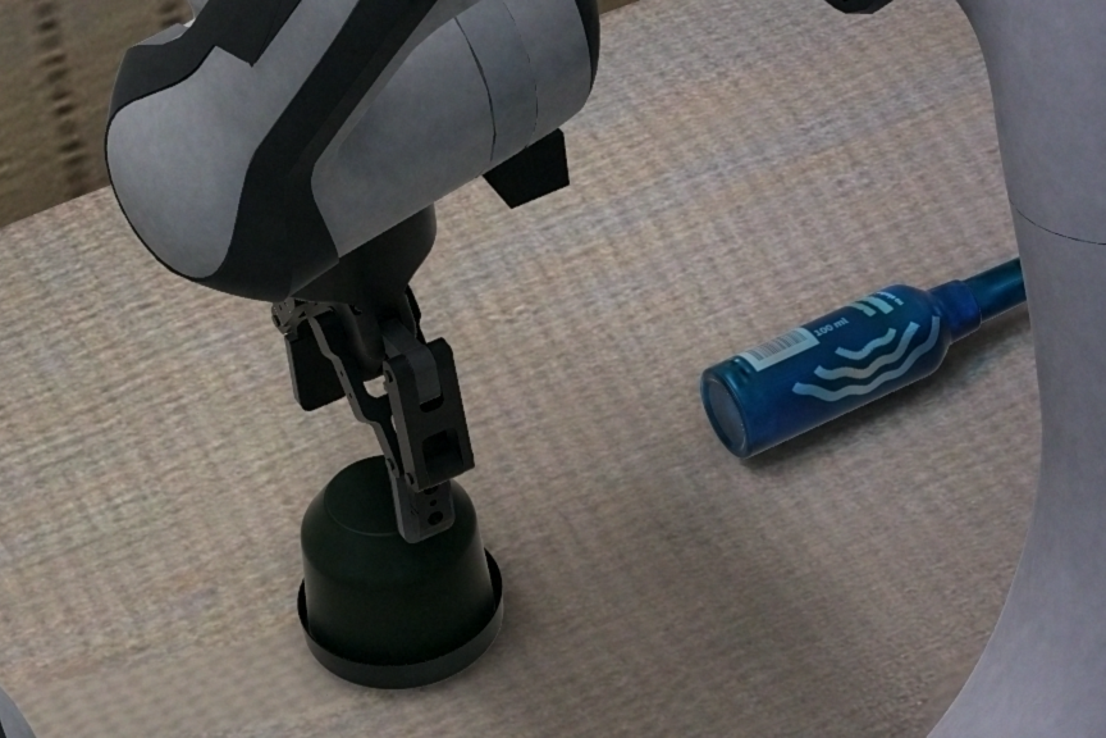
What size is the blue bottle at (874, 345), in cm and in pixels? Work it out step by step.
True size ≈ 12.4 cm
Edge pixels: (709, 421), (976, 299)
Size in the image = sqrt((976 - 709)^2 + (421 - 299)^2) = 294 px
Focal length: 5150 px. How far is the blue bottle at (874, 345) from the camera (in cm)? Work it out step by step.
Depth = focal length * true size / size in the image = 5150 * 12.4 / 294 = 217.2 cm
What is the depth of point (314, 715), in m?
2.048
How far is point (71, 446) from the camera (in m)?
2.184
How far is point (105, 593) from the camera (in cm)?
211.4
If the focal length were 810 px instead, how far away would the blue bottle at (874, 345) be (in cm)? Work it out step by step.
Depth = focal length * true size / size in the image = 810 * 12.4 / 294 = 34.2 cm
